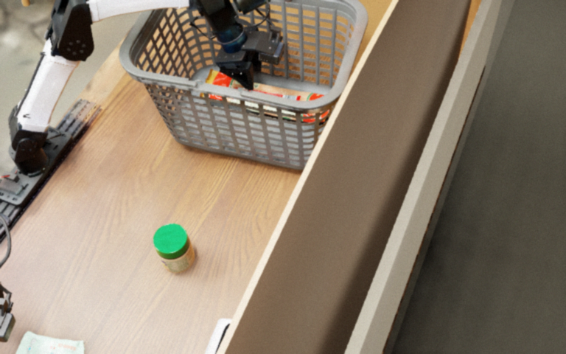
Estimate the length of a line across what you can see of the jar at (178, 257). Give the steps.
Real span ≈ 6.4 cm
Opposite edges: (162, 264), (193, 251)
Span in pixels = sqrt((193 - 162)^2 + (264 - 251)^2) = 34 px
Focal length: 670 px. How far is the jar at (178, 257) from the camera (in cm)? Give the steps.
Depth = focal length * real span / span in pixels = 670 * 6.4 / 34 = 126.1 cm
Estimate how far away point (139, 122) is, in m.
1.532
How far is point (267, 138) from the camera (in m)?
1.316
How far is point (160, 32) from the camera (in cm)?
136.9
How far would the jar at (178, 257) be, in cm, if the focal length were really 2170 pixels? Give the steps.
Depth = focal length * real span / span in pixels = 2170 * 6.4 / 34 = 408.5 cm
